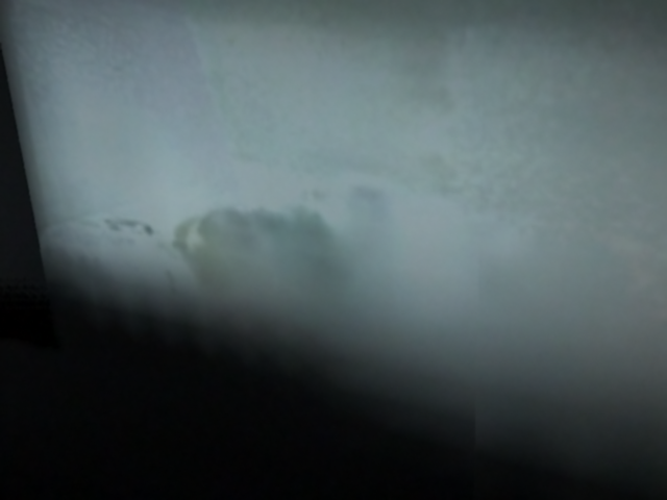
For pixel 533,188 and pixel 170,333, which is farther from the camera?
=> Pixel 170,333, it's more distant.
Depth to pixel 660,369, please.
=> I'd say 0.832 m.
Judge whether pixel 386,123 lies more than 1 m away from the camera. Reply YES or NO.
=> NO.
